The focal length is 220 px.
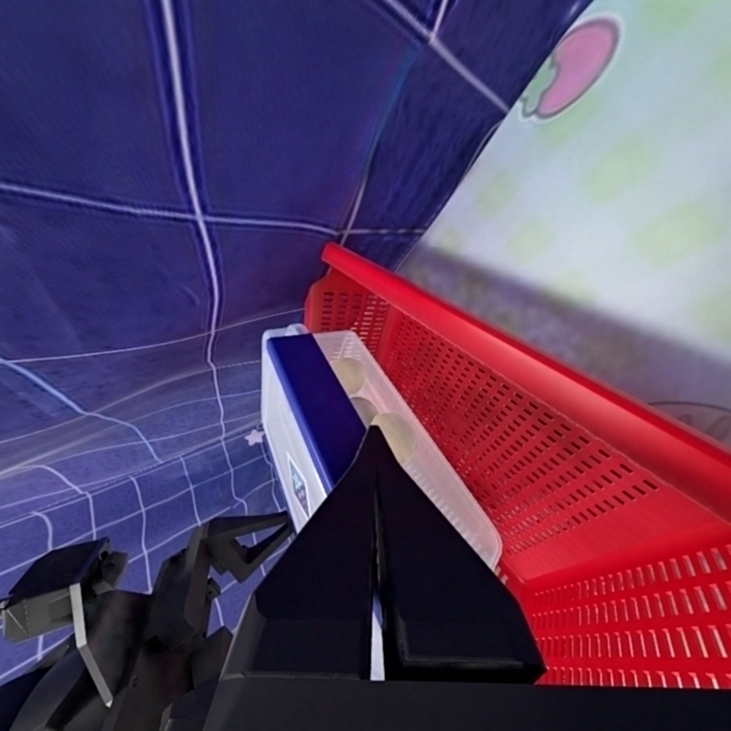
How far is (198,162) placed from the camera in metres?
0.105

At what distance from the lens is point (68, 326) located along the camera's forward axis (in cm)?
13.4

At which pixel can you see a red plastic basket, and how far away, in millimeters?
[703,461], 57 millimeters

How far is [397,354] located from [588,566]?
244mm

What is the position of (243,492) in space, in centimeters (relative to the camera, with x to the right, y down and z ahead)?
(-41.0, 42.6, 73.1)

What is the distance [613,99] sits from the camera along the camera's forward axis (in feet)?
0.386

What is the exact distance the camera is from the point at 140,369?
0.195 m

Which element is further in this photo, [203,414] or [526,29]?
[203,414]

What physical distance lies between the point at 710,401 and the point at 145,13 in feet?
0.976

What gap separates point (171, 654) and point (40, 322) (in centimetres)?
22.2

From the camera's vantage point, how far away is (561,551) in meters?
0.181

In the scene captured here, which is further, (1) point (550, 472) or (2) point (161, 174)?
(1) point (550, 472)

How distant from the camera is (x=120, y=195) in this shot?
4.03 inches

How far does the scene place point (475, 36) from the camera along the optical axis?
117 millimetres

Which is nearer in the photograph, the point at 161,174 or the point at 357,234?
the point at 161,174

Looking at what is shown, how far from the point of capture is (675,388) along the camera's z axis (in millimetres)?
123

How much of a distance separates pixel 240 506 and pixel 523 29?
39.99 inches

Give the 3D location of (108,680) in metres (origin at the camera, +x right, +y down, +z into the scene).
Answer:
(-0.132, 0.162, 0.112)
